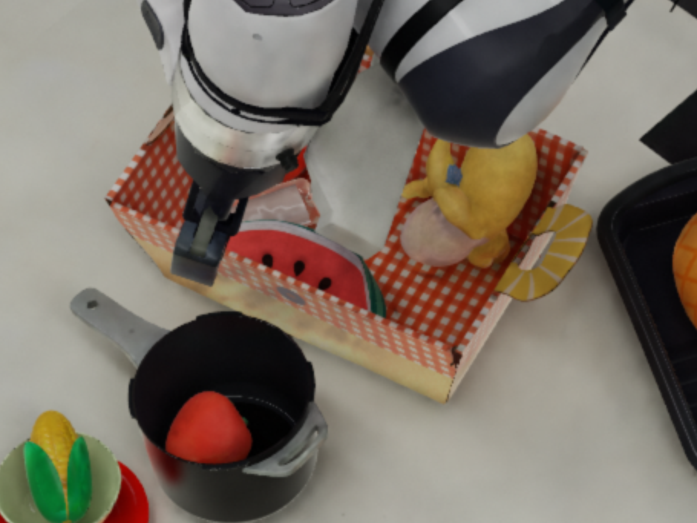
From where this photo was taken, how far away is the spot at column 377, row 270 (m)? 2.11
distance from the spot at column 377, row 270 to the yellow plush toy at pixel column 441, row 226 (m)? 0.08
How much distance separates the camera from the yellow plush toy at pixel column 441, row 226 (m)? 2.04
Estimate the distance between the camera and the toy corn at pixel column 69, row 459. Report lengths in m. 1.99
